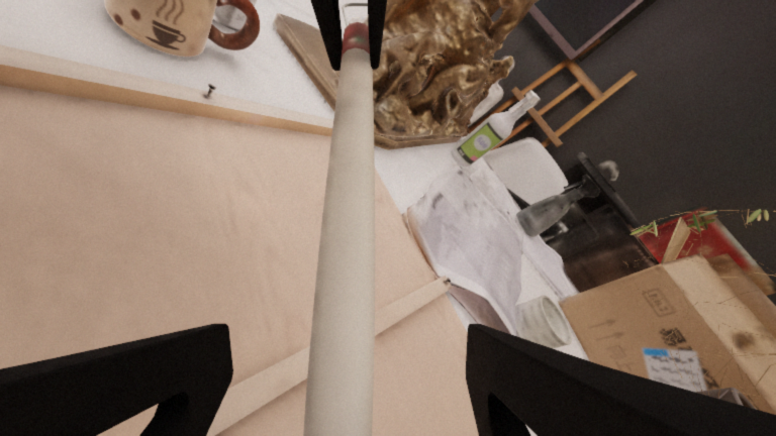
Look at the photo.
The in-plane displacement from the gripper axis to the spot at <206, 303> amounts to 12.5 centimetres left and 5.7 centimetres down.
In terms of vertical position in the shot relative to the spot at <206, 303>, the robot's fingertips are further down.
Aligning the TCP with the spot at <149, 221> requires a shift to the left.
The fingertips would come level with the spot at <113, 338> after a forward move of 9.5 centimetres.
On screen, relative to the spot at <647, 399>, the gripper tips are higher.
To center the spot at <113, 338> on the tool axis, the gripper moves 15.4 centimetres left and 5.8 centimetres down.
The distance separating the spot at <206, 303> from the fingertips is 19.4 centimetres.
